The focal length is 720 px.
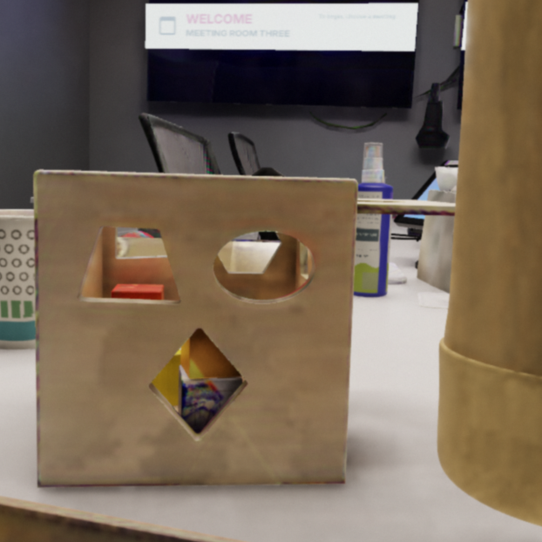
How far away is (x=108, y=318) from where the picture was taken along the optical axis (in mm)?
315

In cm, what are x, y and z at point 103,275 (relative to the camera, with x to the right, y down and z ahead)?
(-10.3, 0.3, 44.1)

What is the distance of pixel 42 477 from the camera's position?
0.320 metres

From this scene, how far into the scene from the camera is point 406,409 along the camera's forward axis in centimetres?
45.2

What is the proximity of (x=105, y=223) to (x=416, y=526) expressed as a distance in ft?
0.597

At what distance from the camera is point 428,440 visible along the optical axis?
0.397m

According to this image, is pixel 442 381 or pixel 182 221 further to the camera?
pixel 182 221

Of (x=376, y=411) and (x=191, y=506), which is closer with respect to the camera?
(x=191, y=506)

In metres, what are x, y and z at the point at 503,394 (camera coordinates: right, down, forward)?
(0.067, 0.036, 0.207)

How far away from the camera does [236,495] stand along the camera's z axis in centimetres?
32.1

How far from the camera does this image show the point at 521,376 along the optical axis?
203 mm

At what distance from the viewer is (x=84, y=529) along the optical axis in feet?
0.541

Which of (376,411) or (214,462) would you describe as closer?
(214,462)

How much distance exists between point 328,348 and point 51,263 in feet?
0.415

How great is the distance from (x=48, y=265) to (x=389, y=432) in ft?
0.697

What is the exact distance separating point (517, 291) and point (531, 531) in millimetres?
139

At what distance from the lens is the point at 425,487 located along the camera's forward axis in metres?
0.335

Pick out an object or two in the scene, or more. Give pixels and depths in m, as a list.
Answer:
- wooden shape sorter cube [131,429]: 0.321 m
